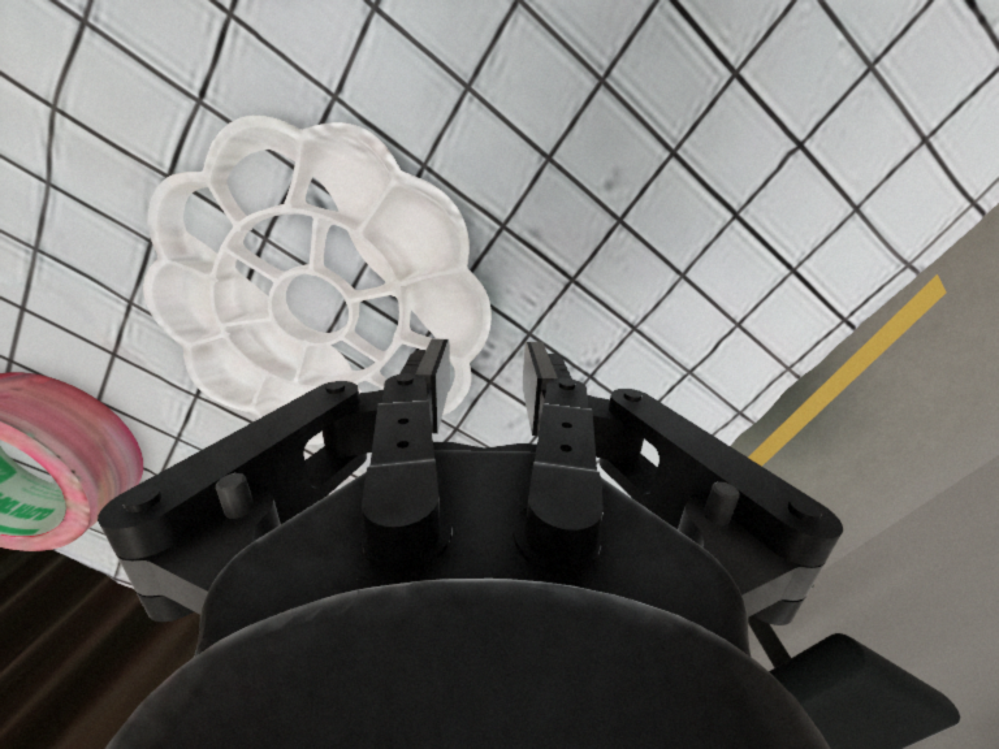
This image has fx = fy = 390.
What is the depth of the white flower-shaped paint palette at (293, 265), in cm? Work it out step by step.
True size ≈ 16.4 cm
Edge pixels: (148, 270), (468, 261)
Size in the image = sqrt((468 - 148)^2 + (270 - 261)^2) = 320 px
Depth = focal length * true size / size in the image = 390 * 16.4 / 320 = 20.0 cm
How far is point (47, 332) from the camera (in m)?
0.225
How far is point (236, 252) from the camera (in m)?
0.198
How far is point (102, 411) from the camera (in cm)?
24.2
